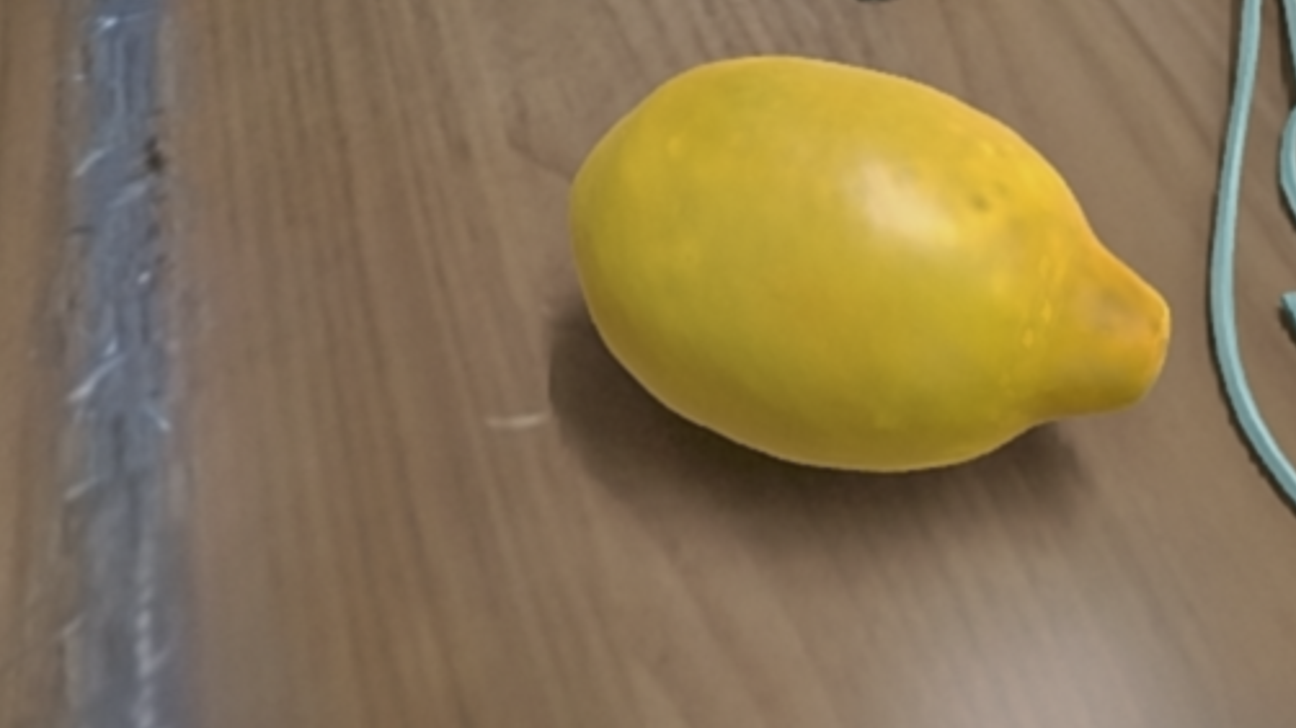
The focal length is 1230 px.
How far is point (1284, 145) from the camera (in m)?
0.22
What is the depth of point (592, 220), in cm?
16.9
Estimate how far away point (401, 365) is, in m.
0.21
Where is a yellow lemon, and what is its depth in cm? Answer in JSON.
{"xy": [951, 259], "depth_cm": 14.8}
